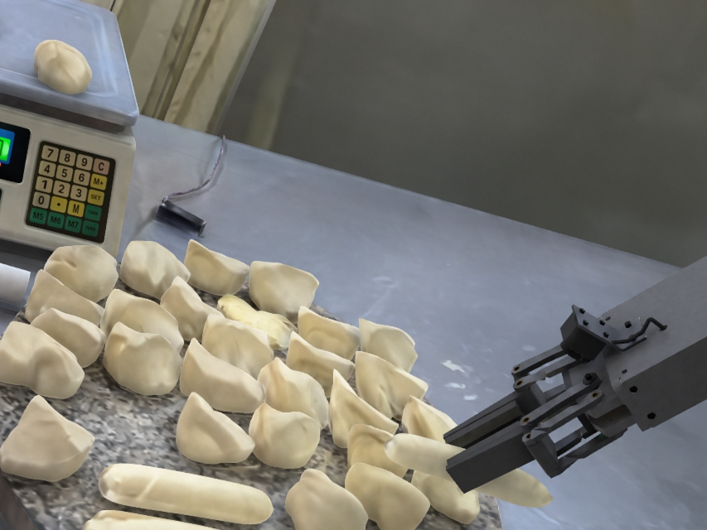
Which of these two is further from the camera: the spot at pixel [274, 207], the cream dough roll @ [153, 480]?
spot at pixel [274, 207]

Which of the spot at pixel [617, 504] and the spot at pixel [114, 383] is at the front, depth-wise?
spot at pixel [114, 383]

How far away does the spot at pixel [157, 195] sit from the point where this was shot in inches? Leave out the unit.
54.8

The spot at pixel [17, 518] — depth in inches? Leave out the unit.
35.9

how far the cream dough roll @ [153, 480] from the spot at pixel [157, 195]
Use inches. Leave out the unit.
19.4

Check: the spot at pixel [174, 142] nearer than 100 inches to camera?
yes

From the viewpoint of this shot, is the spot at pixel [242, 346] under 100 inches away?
yes

